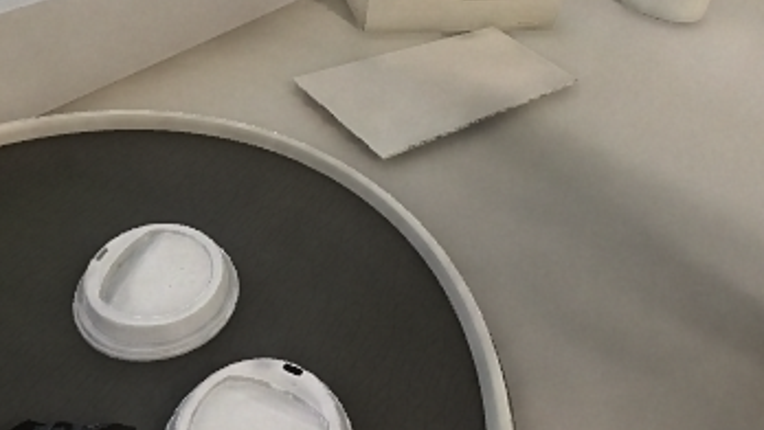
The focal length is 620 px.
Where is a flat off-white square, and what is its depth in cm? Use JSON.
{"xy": [378, 115], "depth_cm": 56.1}
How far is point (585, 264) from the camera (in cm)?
45.5
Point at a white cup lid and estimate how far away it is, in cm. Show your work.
Location: (154, 306)
Opposite edges: (98, 350), (210, 239)
Size in the image = √((210 - 98)² + (350 - 239)²) = 158 px
True size ≈ 8.4 cm
Distance from the camera = focal length · true size / size in the image = 620 · 8.4 / 158 = 33.0 cm
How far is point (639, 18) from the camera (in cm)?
84.6
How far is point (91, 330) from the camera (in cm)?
33.1
